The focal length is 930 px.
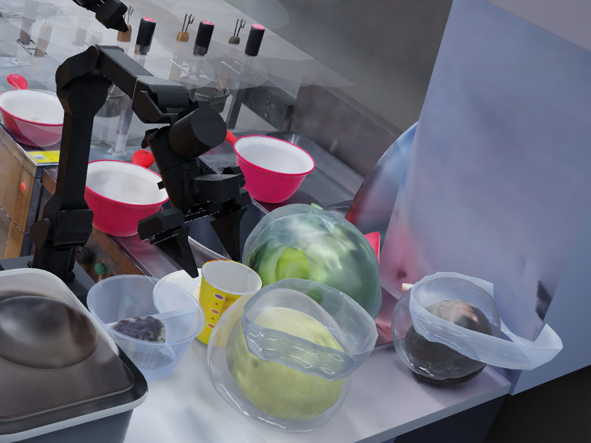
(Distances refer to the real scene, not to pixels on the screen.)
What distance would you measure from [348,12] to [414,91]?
0.290 metres

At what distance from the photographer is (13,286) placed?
1.019m

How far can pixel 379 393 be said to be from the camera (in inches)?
53.29

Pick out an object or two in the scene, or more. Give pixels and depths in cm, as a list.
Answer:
- pink bowl (258, 154): 213.7 cm

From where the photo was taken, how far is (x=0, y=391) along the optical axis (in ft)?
2.845

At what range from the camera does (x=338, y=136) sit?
7.608ft

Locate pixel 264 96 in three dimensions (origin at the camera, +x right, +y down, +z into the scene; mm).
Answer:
(-84, -337, 2488)

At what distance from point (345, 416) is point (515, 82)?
0.540 meters

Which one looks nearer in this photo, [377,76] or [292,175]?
[292,175]

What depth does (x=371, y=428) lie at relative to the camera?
1.273 metres

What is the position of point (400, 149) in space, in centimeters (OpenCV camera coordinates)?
(18.2, -12.4, 159.9)

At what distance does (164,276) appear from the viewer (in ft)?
5.810

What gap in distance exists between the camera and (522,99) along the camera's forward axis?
135.1cm

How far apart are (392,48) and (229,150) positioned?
1.513ft

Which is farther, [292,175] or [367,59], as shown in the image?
[367,59]

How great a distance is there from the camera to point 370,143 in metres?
2.242

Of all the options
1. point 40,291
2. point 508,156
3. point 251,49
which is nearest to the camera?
point 40,291

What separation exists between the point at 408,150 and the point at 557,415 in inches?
29.57
